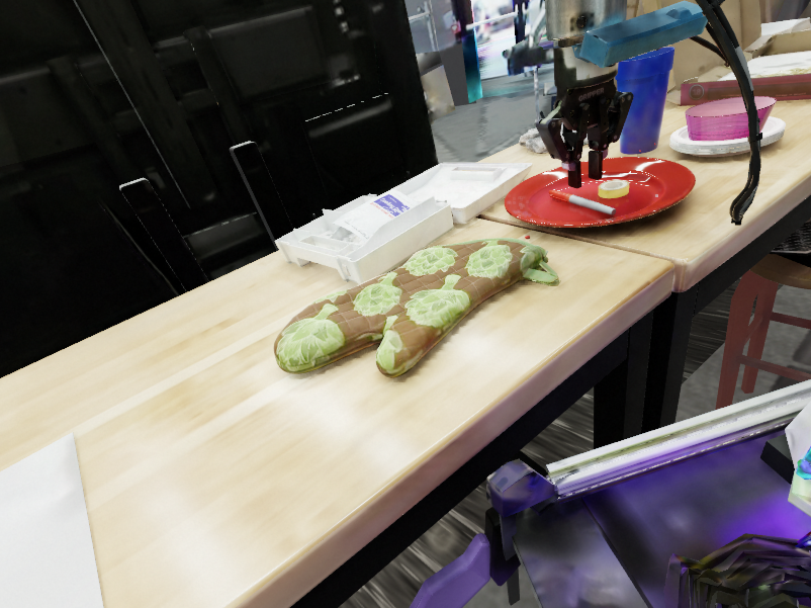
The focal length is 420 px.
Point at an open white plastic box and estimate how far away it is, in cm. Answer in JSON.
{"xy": [410, 230], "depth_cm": 61.8}
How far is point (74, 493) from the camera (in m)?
0.390
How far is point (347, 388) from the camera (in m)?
0.425
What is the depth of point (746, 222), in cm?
50.9
